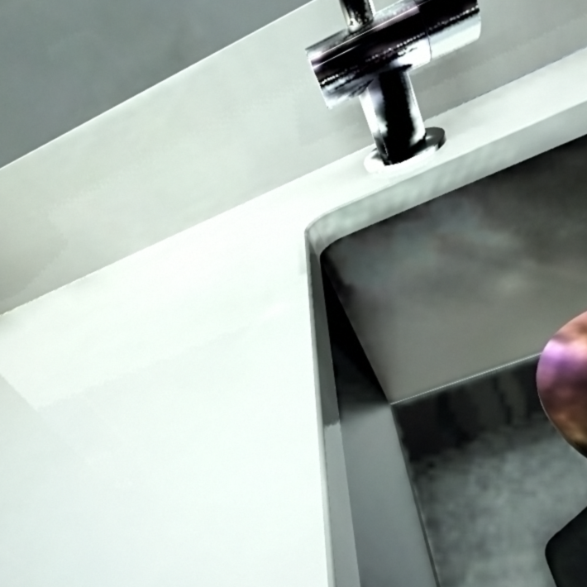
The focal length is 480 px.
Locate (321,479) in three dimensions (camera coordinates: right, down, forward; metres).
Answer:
(0.007, 0.050, 0.128)

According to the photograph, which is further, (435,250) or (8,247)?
(8,247)

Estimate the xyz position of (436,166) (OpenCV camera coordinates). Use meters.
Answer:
(0.082, -0.073, 0.276)

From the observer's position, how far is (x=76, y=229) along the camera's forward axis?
1.290 feet

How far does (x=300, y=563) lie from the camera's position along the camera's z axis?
11.1cm

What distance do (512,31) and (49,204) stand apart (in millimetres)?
363

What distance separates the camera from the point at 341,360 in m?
0.241

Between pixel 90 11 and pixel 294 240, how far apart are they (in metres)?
0.227

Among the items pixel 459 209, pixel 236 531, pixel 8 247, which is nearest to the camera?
pixel 236 531

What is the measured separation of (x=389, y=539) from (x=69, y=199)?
0.336 meters

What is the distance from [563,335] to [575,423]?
3.8cm

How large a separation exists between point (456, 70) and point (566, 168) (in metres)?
0.110

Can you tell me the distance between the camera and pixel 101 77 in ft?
1.167

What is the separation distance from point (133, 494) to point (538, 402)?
26.7 cm

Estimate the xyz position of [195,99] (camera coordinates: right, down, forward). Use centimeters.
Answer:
(-7.0, -13.9, 34.5)

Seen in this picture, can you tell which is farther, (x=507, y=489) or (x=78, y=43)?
(x=78, y=43)

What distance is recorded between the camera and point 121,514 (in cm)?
15.0

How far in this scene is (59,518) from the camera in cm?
16.2

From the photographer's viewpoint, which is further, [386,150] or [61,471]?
[386,150]

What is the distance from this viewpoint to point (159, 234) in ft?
1.299

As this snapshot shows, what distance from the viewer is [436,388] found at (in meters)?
0.362

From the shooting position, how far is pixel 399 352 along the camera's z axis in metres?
0.346

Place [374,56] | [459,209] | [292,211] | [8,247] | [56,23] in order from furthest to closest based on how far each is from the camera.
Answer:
1. [8,247]
2. [56,23]
3. [292,211]
4. [459,209]
5. [374,56]
